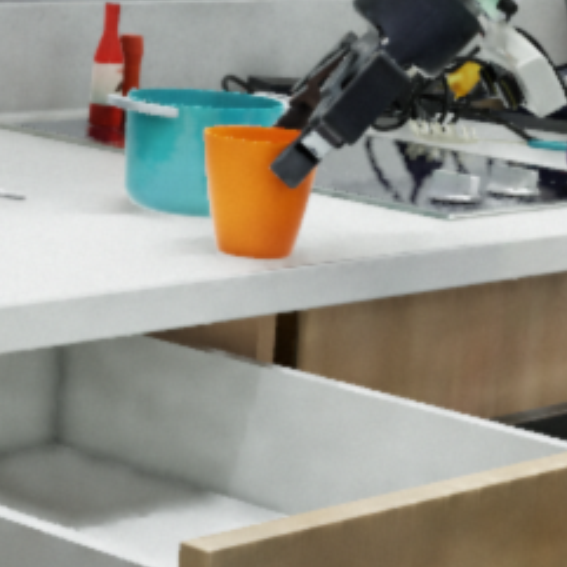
Input: Please compare the orange cup @ column 274, row 219 and the red sauce bottles @ column 102, row 116 and say which is nearer to the camera. Reply in plain English.
Output: The orange cup is closer to the camera.
Input: What's the distance from my viewpoint to the spot at pixel column 17, row 438? Reply in plain English.
Output: I'd estimate 1.86 m.
Input: Depth estimate for the spot at pixel column 417, row 156, please. Reply in plain English.
Output: It's about 2.28 m away.
Input: Check whether the spot at pixel column 549, row 1 lies at a greater depth than the spot at pixel column 236, row 563. Write 1 for yes and 0 for no.
Output: 1
